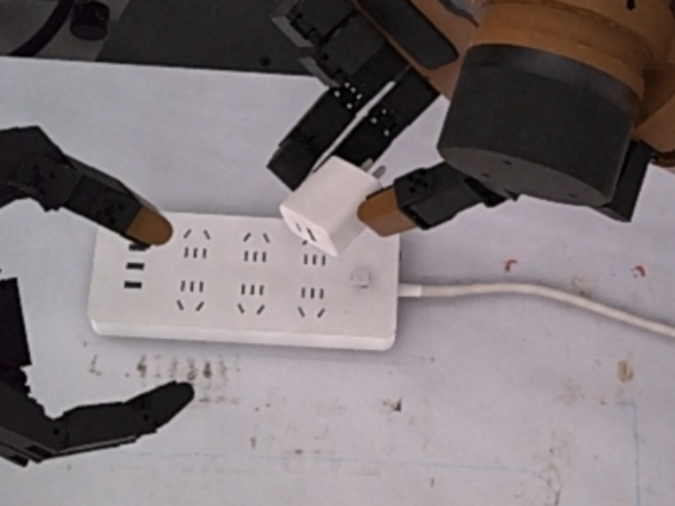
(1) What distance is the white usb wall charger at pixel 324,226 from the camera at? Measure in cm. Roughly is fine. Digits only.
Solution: 82
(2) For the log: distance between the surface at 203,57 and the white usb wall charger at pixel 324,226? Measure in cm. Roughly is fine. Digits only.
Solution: 58
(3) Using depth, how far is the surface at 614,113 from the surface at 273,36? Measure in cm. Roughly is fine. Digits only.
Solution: 86
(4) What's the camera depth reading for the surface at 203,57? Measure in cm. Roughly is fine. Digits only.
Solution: 136
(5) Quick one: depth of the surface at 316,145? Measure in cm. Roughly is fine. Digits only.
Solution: 88
